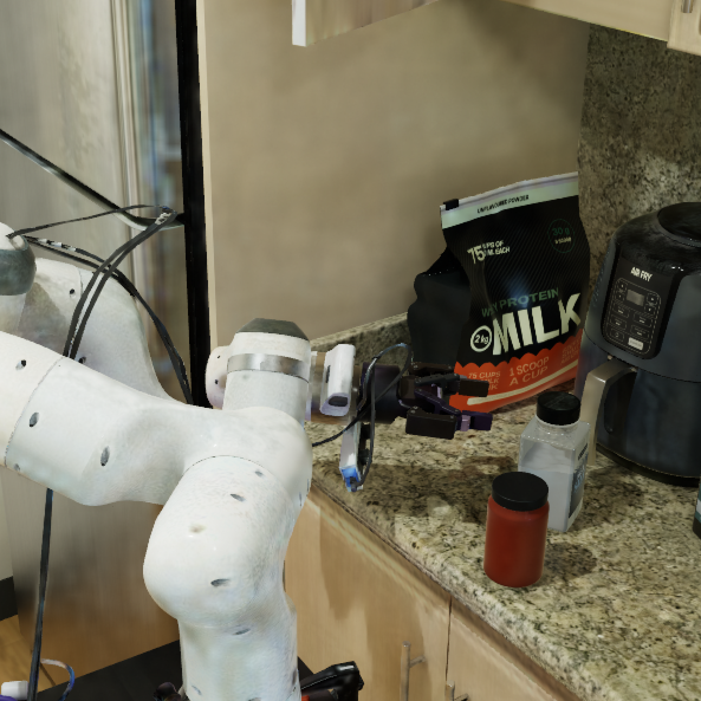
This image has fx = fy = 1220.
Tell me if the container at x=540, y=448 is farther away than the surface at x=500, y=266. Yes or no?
no

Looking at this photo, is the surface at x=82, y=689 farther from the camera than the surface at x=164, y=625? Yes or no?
no

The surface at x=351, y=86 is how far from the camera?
167 centimetres

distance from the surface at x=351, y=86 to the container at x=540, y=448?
56 centimetres

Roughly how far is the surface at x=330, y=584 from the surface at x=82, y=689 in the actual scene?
47 centimetres

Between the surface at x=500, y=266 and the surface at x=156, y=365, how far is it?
51 centimetres

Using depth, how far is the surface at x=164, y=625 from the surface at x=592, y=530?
72 centimetres

